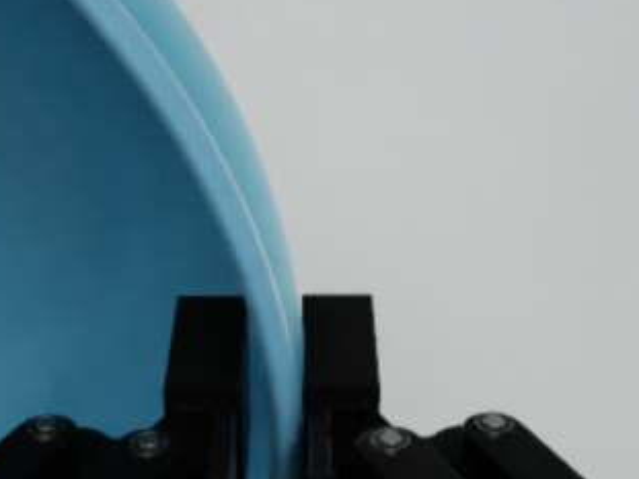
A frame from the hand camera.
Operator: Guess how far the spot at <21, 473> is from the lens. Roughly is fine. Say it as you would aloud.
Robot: Five inches.
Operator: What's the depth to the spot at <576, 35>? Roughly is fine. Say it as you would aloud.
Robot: Fourteen inches.
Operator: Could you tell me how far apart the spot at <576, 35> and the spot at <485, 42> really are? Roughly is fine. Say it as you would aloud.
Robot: One inch.
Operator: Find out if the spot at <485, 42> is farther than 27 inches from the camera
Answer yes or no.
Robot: No.
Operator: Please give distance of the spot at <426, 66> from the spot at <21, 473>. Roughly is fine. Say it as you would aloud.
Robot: Nine inches.
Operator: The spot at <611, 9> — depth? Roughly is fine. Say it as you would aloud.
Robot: Fourteen inches.
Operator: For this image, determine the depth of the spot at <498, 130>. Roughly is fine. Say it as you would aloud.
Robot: Fourteen inches.
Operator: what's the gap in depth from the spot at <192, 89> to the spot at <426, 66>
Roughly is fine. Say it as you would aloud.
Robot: Eight inches.
